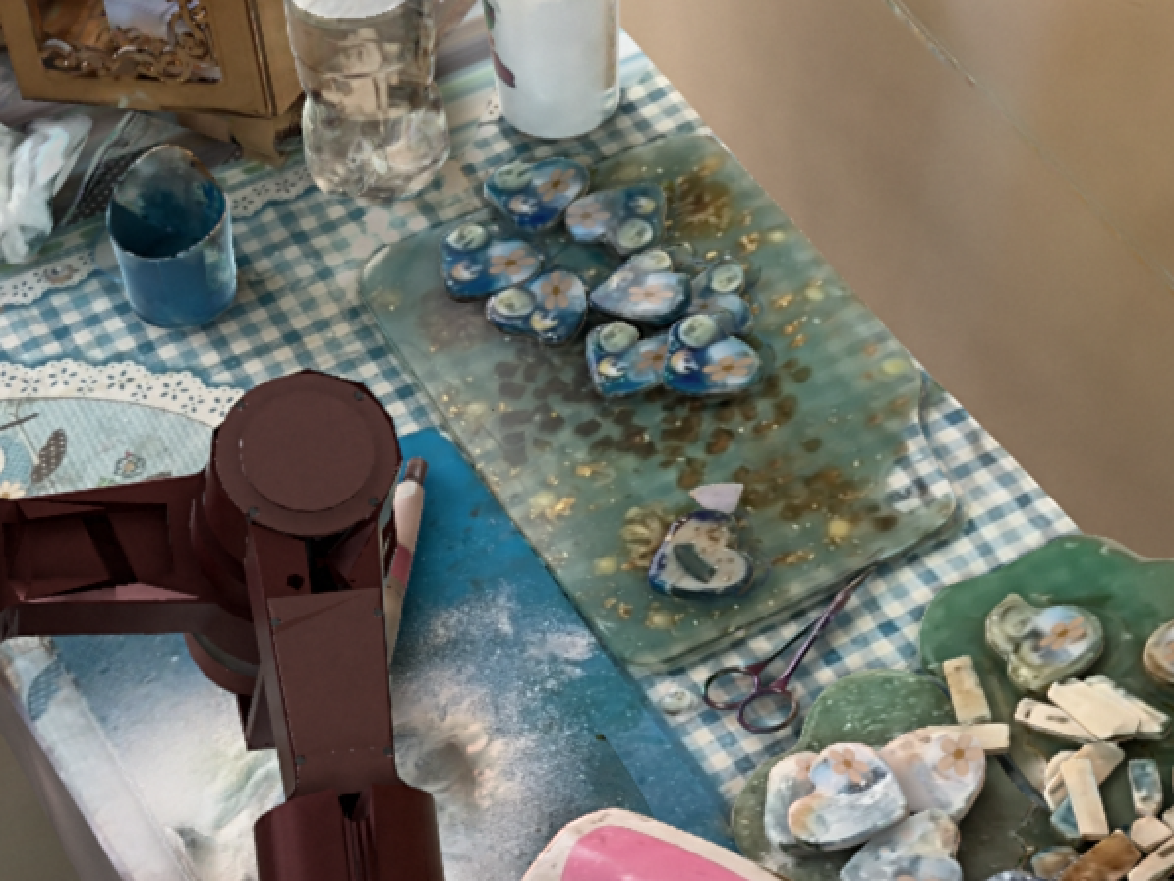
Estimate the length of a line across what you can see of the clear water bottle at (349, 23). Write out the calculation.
Physical size ≈ 7.2 cm
Endpoints: (287, 32), (434, 13)
Size in pixels = √((434 - 287)² + (32 - 13)²) = 148 px
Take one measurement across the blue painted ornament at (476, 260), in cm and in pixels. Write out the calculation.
Physical size ≈ 4.7 cm
Endpoints: (440, 270), (532, 247)
Size in pixels = √((532 - 440)² + (270 - 247)²) = 95 px
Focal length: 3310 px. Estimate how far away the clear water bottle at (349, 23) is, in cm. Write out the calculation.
Depth = focal length · physical size / size in pixels = 3310 · 7.2 / 148 = 161.0 cm
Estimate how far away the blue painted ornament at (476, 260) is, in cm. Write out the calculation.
Depth = focal length · physical size / size in pixels = 3310 · 4.7 / 95 = 163.8 cm
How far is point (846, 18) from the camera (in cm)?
205.9
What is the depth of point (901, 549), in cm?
152.9
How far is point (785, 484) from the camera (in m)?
1.55
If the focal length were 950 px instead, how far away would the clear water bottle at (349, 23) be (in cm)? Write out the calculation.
Depth = focal length · physical size / size in pixels = 950 · 7.2 / 148 = 46.2 cm
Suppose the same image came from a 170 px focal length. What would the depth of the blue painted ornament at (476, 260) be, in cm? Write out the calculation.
Depth = focal length · physical size / size in pixels = 170 · 4.7 / 95 = 8.4 cm
